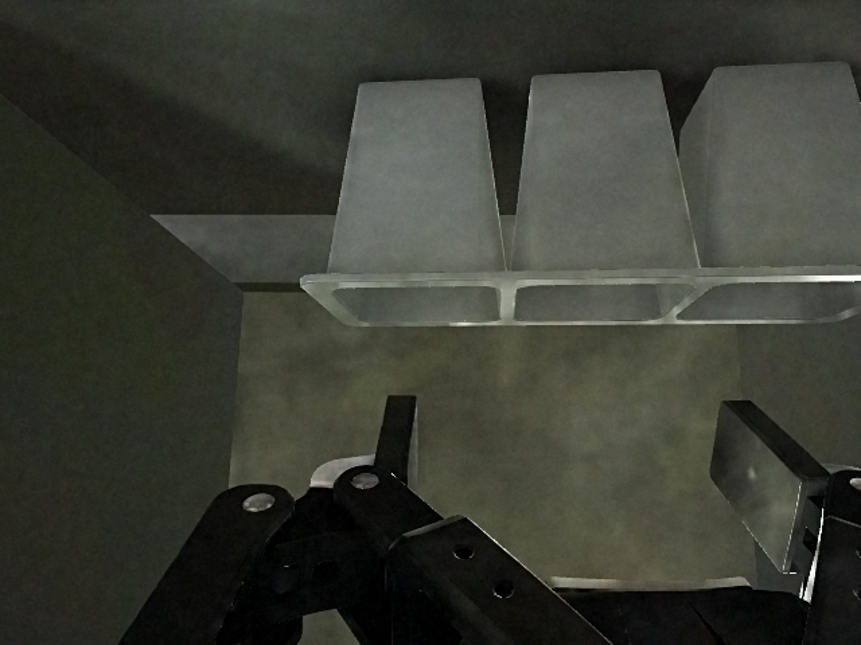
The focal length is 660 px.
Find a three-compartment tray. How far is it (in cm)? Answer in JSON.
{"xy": [606, 148], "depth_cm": 15.3}
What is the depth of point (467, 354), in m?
0.372
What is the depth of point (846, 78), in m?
0.153
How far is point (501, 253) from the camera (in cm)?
15.1
